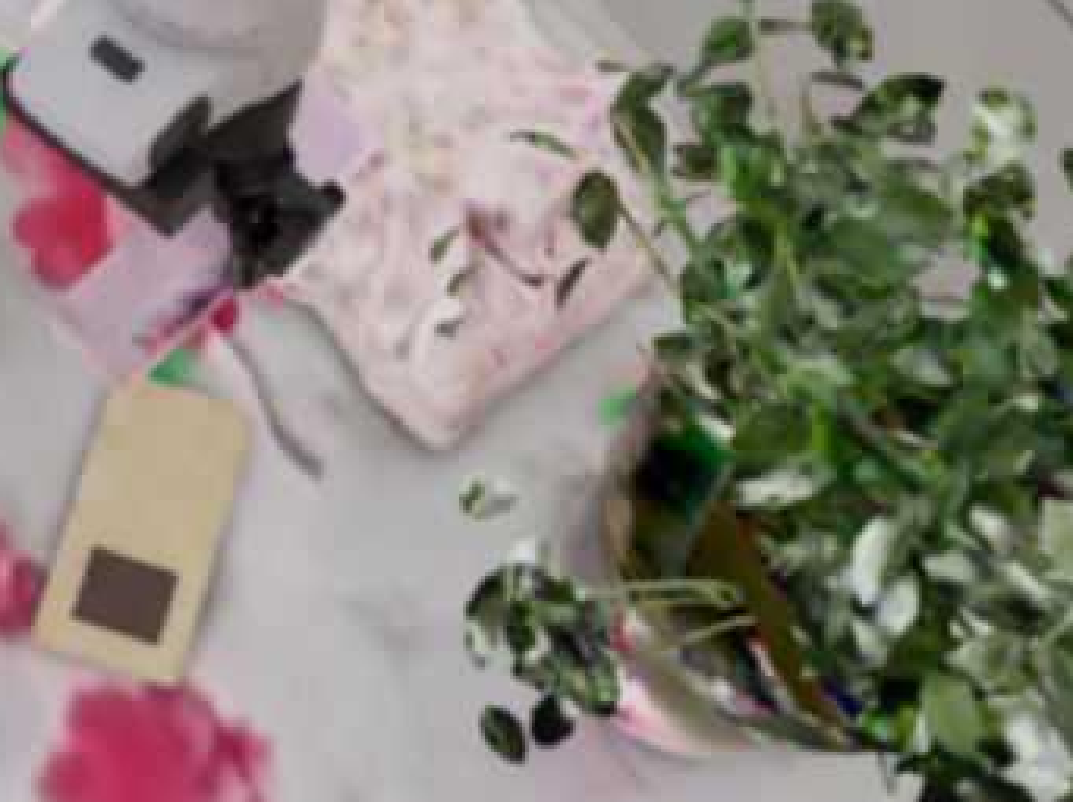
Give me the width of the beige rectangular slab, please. ~7.6 centimetres
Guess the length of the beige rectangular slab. ~15.5 centimetres
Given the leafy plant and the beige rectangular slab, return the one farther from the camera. the beige rectangular slab
